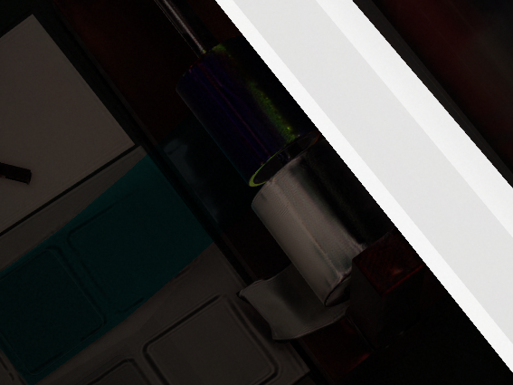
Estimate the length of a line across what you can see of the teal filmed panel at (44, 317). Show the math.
Physical size ~ 12.9 cm
Endpoints: (8, 268), (72, 355)
Size in pixels = sqrt((72 - 8)**2 + (355 - 268)**2) = 108 px
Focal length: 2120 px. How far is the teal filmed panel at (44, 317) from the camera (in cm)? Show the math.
Distance = focal length * physical size / size in pixels = 2120 * 12.9 / 108 = 253.2 cm
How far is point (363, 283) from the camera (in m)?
2.155
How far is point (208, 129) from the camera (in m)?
2.311
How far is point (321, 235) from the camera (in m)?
2.230
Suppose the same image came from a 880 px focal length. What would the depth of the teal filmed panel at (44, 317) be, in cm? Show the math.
Distance = focal length * physical size / size in pixels = 880 * 12.9 / 108 = 105.1 cm
